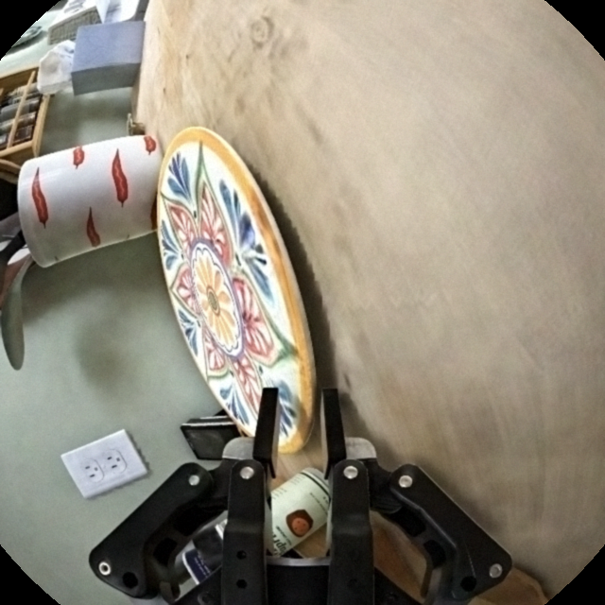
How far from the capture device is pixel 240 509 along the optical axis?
2.48 inches

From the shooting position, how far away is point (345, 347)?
0.371ft

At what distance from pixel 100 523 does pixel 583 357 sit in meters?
0.48

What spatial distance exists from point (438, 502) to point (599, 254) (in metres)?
0.08

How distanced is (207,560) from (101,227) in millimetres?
318

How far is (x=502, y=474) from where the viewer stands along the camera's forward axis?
0.06 meters

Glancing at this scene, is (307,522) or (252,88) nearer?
(252,88)

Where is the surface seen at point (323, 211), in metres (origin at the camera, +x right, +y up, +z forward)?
(0.008, 0.035, 0.098)

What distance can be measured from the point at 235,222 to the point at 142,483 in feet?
1.21

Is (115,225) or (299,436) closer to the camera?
(299,436)

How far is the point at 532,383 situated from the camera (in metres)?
0.05

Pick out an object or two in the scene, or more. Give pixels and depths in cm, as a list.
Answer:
- blue tissue box (111,69): 25.1 cm
- white container (103,213): 21.8 cm
- colourful patterned plate (260,308): 14.1 cm

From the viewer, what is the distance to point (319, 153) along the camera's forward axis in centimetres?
9.0

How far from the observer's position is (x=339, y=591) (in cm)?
3.8

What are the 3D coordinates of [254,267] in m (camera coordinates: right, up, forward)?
(-0.022, 0.016, 0.122)

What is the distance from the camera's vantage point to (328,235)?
3.96 inches

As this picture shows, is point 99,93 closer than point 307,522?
No

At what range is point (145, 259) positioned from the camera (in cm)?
35.6
